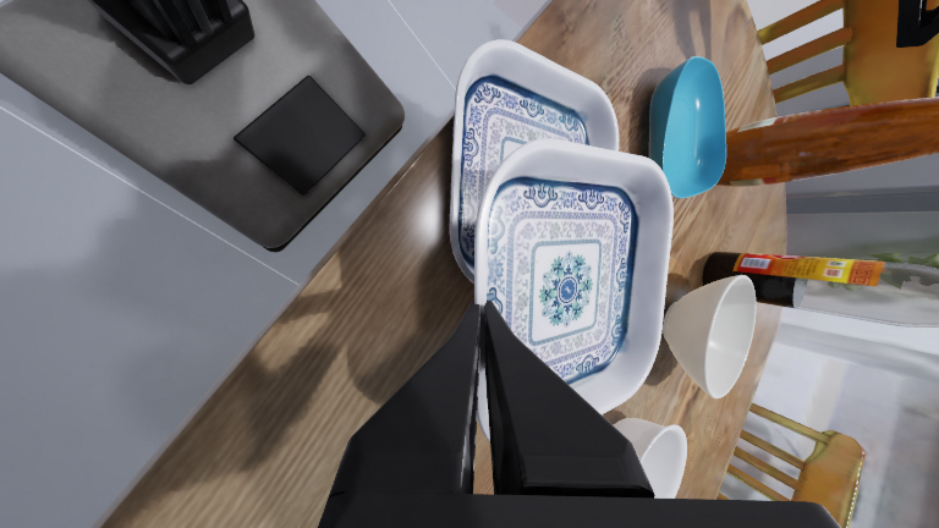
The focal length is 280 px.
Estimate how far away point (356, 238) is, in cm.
15.6
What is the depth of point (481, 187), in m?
0.186
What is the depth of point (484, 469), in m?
0.227
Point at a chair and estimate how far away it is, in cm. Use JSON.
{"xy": [836, 463], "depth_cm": 88.0}
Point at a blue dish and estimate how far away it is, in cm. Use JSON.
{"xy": [702, 137], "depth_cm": 32.6}
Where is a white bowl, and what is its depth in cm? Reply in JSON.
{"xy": [702, 340], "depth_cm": 28.5}
